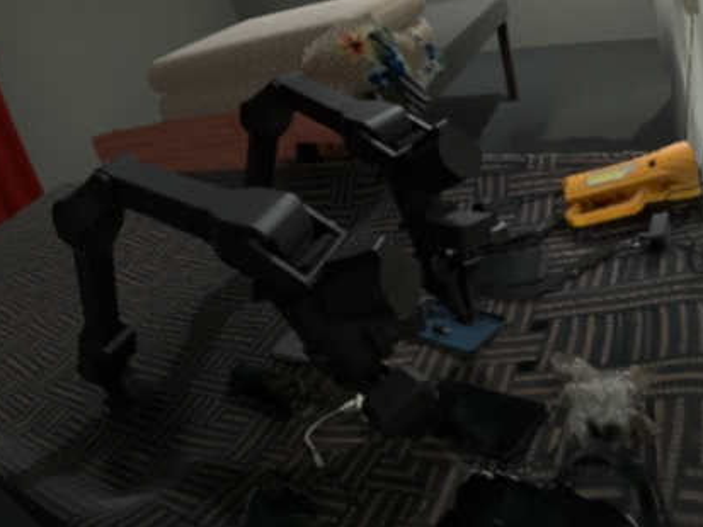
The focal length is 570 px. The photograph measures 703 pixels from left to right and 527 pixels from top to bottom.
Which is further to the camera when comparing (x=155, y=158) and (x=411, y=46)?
(x=155, y=158)

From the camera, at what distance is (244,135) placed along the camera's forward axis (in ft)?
4.465

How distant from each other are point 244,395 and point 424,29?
4.272 feet

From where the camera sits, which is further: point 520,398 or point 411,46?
point 411,46

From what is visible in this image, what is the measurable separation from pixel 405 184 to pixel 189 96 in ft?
3.695

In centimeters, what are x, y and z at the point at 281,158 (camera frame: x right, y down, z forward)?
(-16.7, -25.2, 135.5)

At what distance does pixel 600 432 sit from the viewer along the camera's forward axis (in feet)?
1.665

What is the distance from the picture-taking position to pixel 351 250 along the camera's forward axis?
458 millimetres

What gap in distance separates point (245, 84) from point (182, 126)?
0.207 m

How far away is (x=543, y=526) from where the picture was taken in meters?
0.404

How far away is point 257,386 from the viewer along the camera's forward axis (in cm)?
79.3

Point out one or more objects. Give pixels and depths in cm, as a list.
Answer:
- yellow torch (627, 186): 82.0 cm
- black smartphone (474, 419): 60.5 cm
- floral bedding (341, 60): 117.3 cm
- black rounded slab (513, 276): 83.4 cm
- dark green flat polygon (276, 515): 54.3 cm

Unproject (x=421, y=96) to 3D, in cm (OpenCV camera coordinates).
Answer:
(15.3, -35.6, 118.4)

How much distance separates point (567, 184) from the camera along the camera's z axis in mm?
887

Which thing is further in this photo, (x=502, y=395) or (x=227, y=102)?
(x=227, y=102)

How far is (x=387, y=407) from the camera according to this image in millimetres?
477

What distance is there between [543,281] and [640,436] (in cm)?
34.1

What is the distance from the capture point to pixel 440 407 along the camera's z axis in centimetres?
64.8
